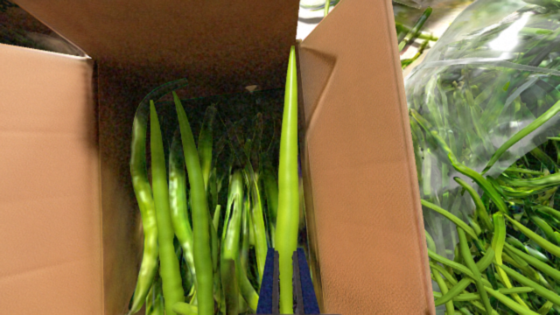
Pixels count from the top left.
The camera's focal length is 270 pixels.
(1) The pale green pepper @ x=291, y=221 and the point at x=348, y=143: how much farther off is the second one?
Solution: Roughly 1.2 in.
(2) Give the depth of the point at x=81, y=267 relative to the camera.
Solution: Roughly 8.2 in.
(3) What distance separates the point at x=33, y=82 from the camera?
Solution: Roughly 8.0 in.
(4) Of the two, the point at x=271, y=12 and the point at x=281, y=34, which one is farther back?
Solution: The point at x=281, y=34.
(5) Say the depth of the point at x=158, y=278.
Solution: Roughly 9.6 in.
